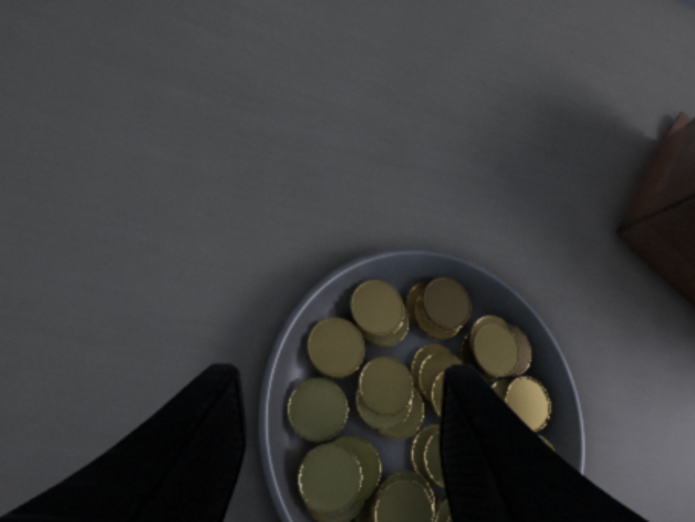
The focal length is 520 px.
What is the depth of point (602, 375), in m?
0.361
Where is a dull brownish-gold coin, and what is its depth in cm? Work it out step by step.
Pixel: (438, 300)
Edges: (447, 277), (447, 329)
Size in pixels = 329 - 277 = 52 px
Real size ~ 3.3 cm
Depth = focal length * real size / size in pixels = 520 * 3.3 / 52 = 33.0 cm
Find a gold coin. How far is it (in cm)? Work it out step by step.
Pixel: (375, 302)
Edges: (377, 280), (377, 335)
Size in pixels = 335 - 280 = 55 px
Real size ~ 3.3 cm
Depth = focal length * real size / size in pixels = 520 * 3.3 / 55 = 31.2 cm
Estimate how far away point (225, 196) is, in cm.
30.5
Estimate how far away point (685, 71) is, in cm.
52.5
